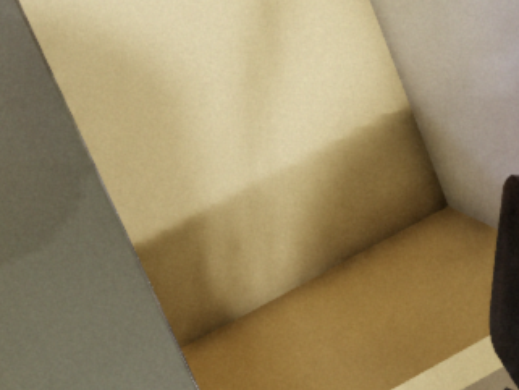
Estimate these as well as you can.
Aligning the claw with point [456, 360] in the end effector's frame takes 103 mm to the right and 123 mm down.
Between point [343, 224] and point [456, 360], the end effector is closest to point [456, 360].
